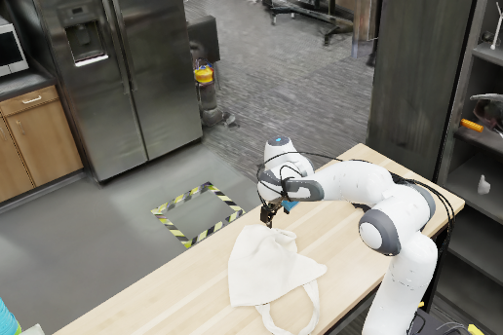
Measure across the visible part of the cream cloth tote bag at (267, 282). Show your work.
True span ≈ 33.5 cm
Opposite edges: (228, 274), (318, 293)
Apparent span = √((318 − 228)² + (293 − 274)²) = 92 px
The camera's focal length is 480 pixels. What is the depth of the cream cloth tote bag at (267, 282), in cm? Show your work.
Depth = focal length × true span ÷ apparent span = 480 × 33.5 ÷ 92 = 174.8 cm
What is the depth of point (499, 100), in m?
2.144
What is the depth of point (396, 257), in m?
1.161
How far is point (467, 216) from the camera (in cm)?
286.8
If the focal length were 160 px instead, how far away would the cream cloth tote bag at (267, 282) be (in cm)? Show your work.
Depth = focal length × true span ÷ apparent span = 160 × 33.5 ÷ 92 = 58.3 cm
